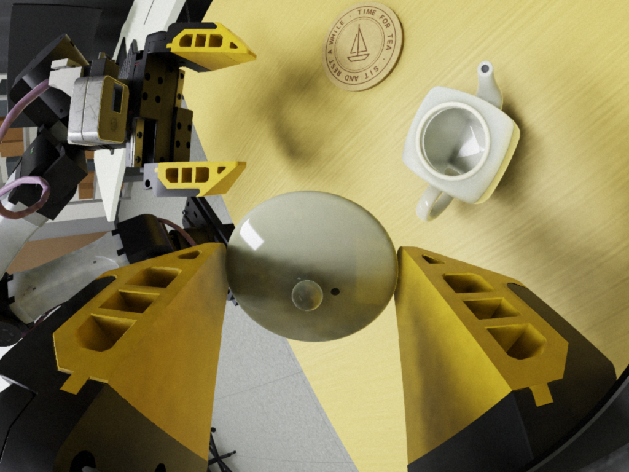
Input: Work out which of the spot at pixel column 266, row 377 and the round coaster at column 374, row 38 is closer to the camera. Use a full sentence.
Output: Comparing the spot at pixel column 266, row 377 and the round coaster at column 374, row 38, the smaller distance from the camera belongs to the round coaster at column 374, row 38.
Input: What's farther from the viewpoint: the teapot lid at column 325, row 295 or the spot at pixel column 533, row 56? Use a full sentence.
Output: Of the teapot lid at column 325, row 295 and the spot at pixel column 533, row 56, the camera is farther from the spot at pixel column 533, row 56.
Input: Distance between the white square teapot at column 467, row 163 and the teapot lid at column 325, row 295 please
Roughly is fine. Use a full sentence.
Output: Measured point to point, the white square teapot at column 467, row 163 and the teapot lid at column 325, row 295 are 19 cm apart.
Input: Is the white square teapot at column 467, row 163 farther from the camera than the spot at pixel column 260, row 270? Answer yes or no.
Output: yes
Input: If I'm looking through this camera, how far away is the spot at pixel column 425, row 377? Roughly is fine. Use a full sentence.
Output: Looking through the camera, the spot at pixel column 425, row 377 is about 7 cm away.
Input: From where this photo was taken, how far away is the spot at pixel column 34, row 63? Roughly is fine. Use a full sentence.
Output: The spot at pixel column 34, row 63 appears at a camera distance of 17 cm.
